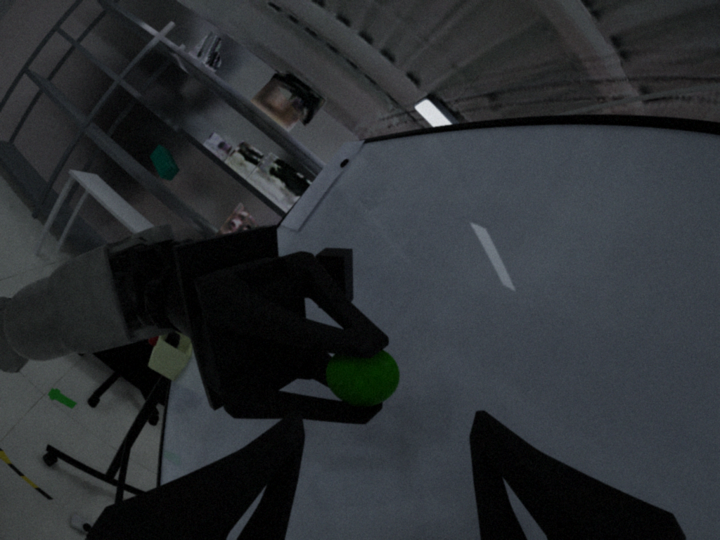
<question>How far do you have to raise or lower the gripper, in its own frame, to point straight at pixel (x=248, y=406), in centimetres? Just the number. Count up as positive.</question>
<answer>-2</answer>
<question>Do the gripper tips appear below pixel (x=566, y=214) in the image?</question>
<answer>yes</answer>
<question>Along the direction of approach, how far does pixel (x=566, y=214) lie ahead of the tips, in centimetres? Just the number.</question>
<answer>17</answer>
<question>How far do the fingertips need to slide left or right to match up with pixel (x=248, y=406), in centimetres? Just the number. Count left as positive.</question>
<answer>7</answer>
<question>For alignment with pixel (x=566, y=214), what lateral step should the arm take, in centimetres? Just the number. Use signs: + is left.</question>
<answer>-15</answer>
